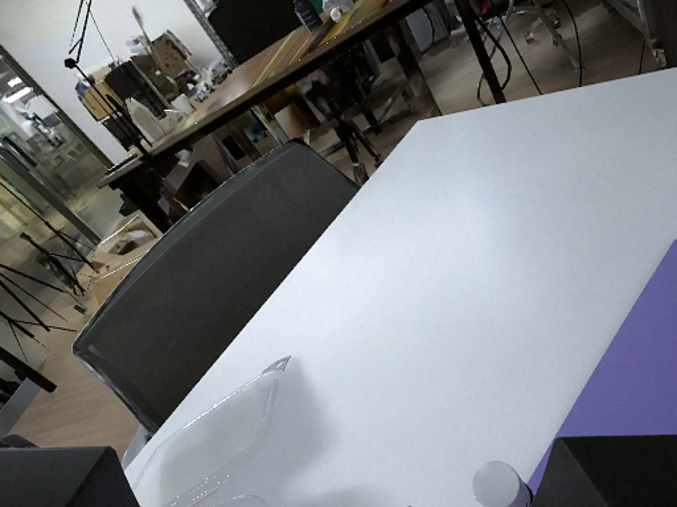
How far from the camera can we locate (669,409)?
259 mm

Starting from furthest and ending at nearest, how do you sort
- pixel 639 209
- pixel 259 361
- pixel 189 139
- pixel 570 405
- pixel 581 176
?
pixel 189 139, pixel 259 361, pixel 581 176, pixel 639 209, pixel 570 405

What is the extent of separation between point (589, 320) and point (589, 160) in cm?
20.1

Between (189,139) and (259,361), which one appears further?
(189,139)

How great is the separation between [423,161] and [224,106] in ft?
3.566

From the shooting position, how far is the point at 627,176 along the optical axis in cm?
41.2

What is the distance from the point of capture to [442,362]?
373 millimetres

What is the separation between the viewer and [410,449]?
1.091ft

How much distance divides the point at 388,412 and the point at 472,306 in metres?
0.114

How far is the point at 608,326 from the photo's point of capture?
0.318 m

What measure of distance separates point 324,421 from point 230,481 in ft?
0.320

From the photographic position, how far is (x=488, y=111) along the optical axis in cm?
65.1

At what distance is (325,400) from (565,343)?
0.202m

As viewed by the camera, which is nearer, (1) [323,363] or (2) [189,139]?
(1) [323,363]

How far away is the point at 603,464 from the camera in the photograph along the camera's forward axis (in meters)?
0.044

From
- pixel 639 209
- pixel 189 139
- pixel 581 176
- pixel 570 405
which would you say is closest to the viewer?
pixel 570 405

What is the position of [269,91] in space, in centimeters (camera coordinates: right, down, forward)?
(-22.6, -52.9, 151.4)

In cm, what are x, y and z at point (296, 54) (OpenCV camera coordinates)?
(-13.6, -65.3, 151.8)

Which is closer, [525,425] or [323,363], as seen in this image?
[525,425]

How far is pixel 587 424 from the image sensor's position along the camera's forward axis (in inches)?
10.90

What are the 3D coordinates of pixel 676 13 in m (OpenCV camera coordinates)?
(1.038, -0.738, 1.410)

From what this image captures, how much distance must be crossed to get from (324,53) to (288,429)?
1.265m

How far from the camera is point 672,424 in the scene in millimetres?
253
